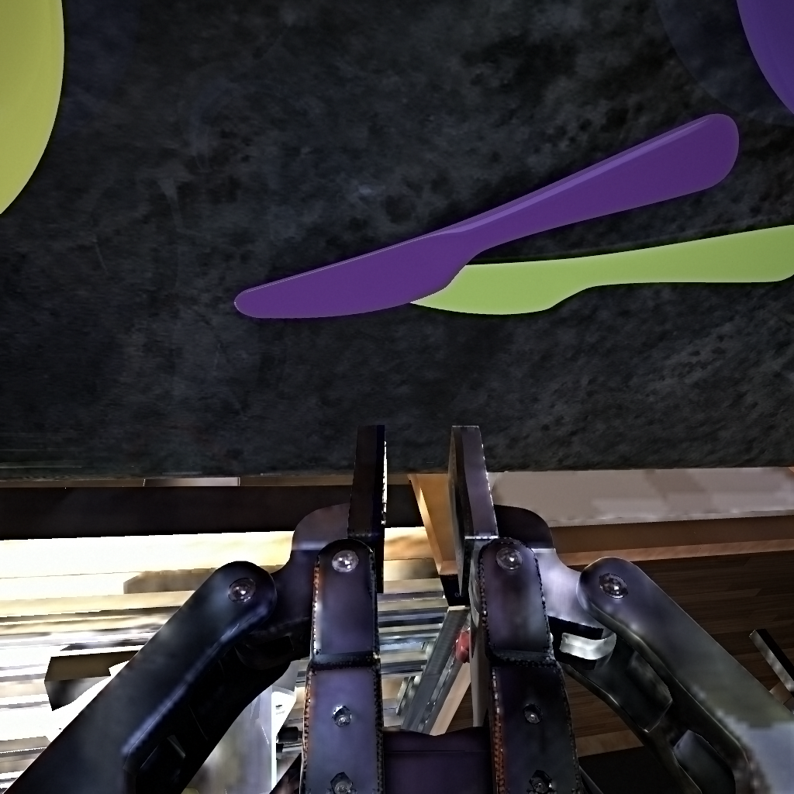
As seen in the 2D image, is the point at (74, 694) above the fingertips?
nope
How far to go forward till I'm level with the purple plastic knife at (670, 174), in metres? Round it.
0.08
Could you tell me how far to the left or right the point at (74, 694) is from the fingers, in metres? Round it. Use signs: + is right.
-0.24
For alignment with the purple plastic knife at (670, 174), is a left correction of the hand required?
nope
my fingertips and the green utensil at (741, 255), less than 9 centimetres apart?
nope
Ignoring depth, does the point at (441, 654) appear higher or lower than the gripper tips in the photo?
lower
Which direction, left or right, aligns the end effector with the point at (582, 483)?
right
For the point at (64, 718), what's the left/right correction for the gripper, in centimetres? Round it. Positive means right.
-24
